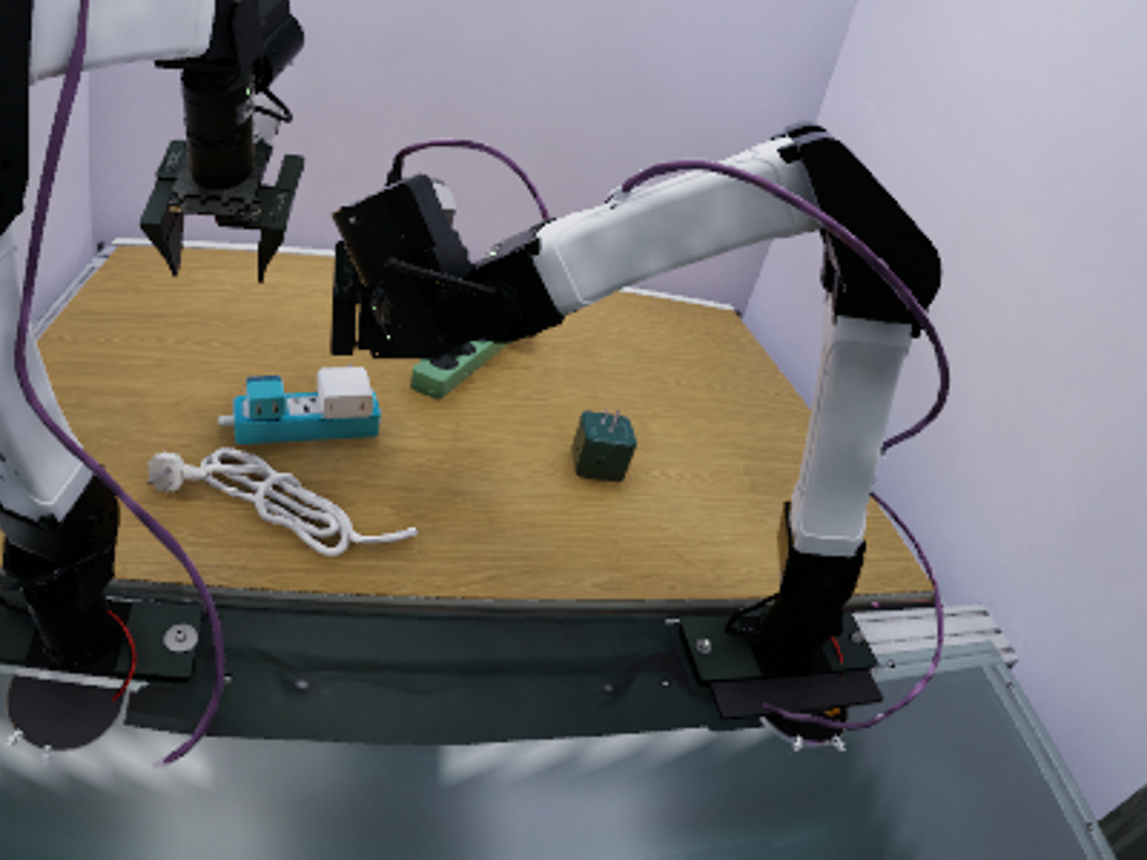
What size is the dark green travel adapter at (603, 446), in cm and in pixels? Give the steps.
Actual span: about 7.3 cm
Edge pixels: (603, 412), (603, 480)
Apparent span = 480 - 412 = 68 px
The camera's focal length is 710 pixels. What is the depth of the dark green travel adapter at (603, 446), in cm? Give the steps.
Depth = focal length * actual span / apparent span = 710 * 7.3 / 68 = 76.2 cm
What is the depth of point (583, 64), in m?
0.986
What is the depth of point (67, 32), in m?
0.250
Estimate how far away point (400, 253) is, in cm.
46.2
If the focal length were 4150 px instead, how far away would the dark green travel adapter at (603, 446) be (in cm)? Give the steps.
Depth = focal length * actual span / apparent span = 4150 * 7.3 / 68 = 445.5 cm
